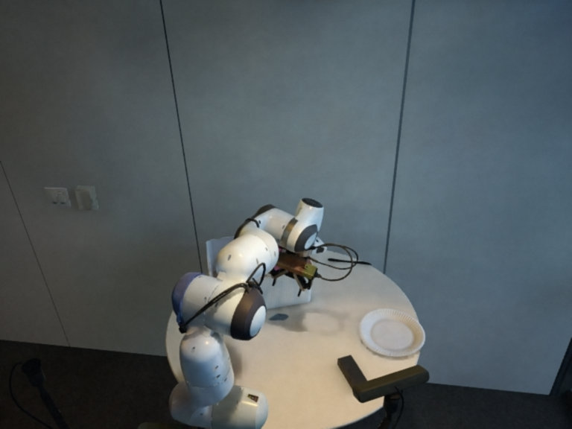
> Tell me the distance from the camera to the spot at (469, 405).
2.60 m
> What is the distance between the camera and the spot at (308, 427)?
1.31 m
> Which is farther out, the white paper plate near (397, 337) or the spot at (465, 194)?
the spot at (465, 194)
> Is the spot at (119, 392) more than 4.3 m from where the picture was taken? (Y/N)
N
